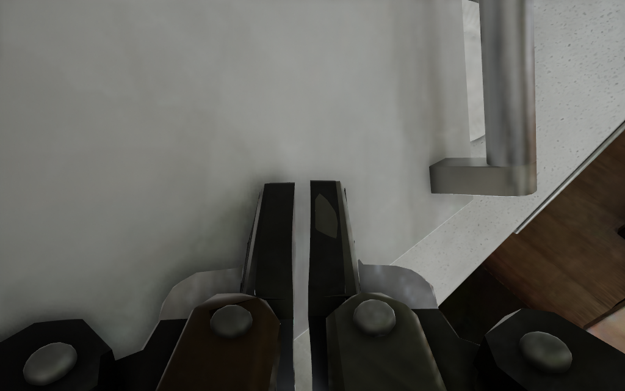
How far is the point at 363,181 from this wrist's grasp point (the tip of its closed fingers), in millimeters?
36

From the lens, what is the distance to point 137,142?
72 mm

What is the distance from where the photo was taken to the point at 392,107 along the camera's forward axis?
137 millimetres

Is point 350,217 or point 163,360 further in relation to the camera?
point 350,217

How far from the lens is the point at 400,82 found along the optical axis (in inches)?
5.52

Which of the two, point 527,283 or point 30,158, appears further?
point 527,283

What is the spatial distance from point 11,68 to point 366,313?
0.193ft

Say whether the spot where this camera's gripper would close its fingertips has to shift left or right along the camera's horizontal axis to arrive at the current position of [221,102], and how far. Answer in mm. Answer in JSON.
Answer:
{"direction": "left", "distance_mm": 18}

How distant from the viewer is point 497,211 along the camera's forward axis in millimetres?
692

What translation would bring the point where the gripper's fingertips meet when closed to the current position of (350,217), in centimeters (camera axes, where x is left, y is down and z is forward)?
(-1.2, 0.2, 2.7)

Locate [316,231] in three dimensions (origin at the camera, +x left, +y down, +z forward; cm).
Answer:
(-0.1, 0.6, 7.1)

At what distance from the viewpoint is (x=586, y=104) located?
1.880ft

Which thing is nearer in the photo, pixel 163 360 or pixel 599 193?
pixel 163 360

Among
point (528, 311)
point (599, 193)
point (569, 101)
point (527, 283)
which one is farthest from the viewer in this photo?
point (527, 283)

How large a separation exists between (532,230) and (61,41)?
1.72 meters

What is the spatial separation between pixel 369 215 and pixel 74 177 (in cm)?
8.5

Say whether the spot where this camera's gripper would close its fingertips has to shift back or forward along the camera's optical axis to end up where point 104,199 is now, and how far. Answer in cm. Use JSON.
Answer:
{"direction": "back", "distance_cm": 2.6}

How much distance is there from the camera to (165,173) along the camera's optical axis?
77 millimetres

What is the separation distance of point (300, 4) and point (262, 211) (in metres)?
0.06

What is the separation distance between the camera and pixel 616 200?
1351 millimetres

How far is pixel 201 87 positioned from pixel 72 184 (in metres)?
0.03

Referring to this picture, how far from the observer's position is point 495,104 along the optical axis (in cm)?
13.8

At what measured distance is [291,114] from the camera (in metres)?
0.10

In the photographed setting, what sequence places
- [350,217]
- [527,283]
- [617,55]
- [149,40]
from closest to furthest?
[149,40]
[350,217]
[617,55]
[527,283]

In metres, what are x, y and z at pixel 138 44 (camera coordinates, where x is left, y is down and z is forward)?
(0.030, -0.026, 0.072)

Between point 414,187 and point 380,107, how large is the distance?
36mm

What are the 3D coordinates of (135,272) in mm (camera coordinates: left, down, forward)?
(31, 14, 73)
